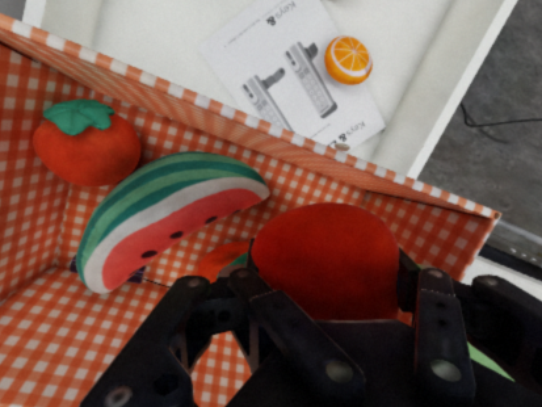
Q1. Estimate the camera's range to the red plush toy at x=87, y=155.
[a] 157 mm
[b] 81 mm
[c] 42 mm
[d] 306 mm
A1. a

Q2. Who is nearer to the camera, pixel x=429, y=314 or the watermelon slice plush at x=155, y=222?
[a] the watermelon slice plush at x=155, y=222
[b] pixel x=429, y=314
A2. b

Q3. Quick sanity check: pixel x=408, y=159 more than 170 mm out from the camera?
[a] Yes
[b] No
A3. a

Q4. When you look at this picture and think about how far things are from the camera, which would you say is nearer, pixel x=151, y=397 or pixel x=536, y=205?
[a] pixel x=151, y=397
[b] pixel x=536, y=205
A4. a

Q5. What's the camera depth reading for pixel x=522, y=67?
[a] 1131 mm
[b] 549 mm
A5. a

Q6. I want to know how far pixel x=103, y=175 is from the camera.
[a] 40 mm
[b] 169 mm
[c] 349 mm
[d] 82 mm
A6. b

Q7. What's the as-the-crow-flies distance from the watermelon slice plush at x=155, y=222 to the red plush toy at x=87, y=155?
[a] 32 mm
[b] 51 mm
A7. b

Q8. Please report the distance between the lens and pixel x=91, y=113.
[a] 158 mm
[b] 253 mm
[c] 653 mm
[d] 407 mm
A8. a

